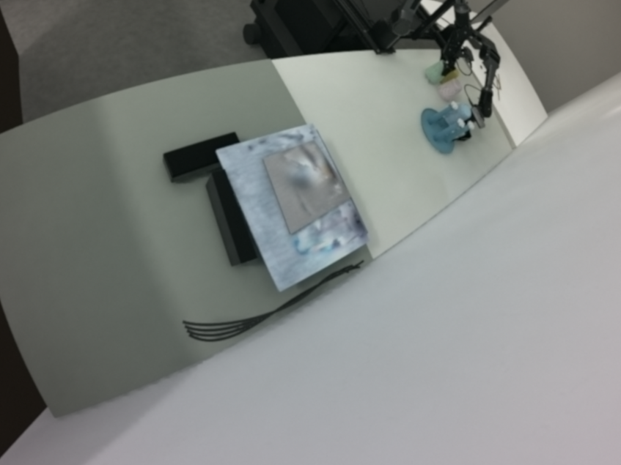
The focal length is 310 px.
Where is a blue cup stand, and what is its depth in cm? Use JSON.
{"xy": [429, 119], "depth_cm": 98.0}
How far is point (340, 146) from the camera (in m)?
0.81
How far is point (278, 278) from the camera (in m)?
0.56
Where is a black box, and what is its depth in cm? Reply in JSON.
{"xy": [198, 154], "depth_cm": 60.8}
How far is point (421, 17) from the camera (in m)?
1.29
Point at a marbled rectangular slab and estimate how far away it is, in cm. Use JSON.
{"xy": [277, 254], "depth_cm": 56.9}
